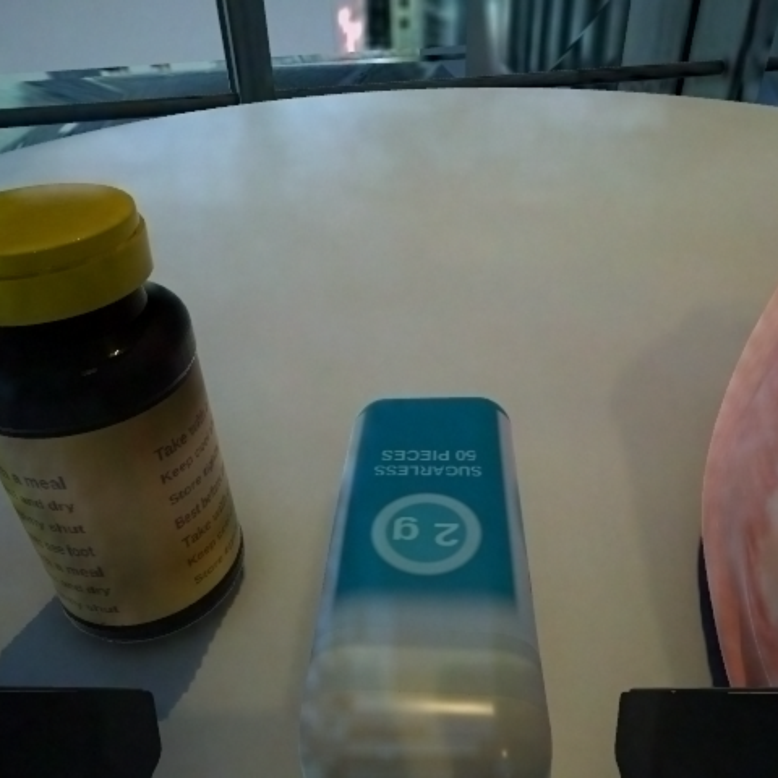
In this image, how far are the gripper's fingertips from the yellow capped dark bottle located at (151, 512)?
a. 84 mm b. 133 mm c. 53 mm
a
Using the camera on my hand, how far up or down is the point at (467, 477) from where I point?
Up by 14 mm
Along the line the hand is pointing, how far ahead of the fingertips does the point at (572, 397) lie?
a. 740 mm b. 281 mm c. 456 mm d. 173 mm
d
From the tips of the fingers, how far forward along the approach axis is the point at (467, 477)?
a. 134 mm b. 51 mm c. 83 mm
b
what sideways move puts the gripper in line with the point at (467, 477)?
Right by 14 mm
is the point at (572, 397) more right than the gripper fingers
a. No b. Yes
b
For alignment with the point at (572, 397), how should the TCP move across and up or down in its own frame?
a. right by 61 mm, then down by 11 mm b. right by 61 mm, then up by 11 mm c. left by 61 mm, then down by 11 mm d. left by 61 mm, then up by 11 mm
a
